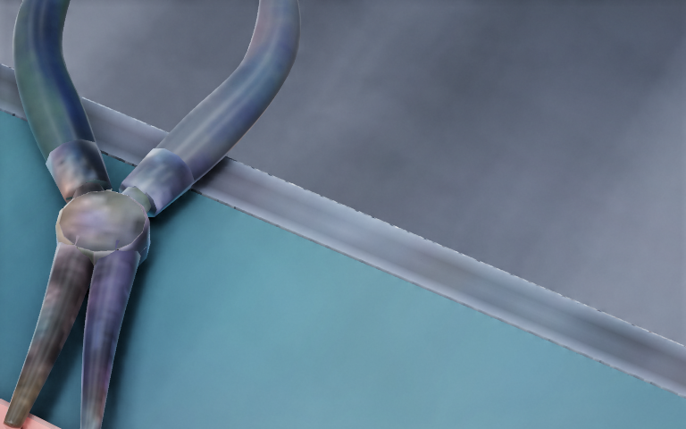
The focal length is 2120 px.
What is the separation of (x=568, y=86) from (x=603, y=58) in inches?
1.51

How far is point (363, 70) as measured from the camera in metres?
1.482

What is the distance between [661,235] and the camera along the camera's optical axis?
138.7cm

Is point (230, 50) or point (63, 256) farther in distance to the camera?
point (230, 50)

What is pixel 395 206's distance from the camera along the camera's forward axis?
1400 millimetres

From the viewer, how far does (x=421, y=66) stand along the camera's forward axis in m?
1.485

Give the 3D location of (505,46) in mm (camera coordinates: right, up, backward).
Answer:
(115, 119, -1500)

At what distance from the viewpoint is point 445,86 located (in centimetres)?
147.3

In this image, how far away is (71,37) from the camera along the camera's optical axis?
1497 millimetres

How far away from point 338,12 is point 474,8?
0.321 ft

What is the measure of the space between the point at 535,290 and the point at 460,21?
1.074m

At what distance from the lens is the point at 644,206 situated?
55.24 inches

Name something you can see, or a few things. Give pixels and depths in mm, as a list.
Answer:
- needle nose pliers (103, 249): 443 mm

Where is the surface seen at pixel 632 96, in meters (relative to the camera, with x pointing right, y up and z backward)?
(0.201, 0.082, -1.470)

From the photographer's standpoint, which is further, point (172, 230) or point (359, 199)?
point (359, 199)

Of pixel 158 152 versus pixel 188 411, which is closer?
pixel 188 411

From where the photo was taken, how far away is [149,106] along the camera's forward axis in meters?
1.455
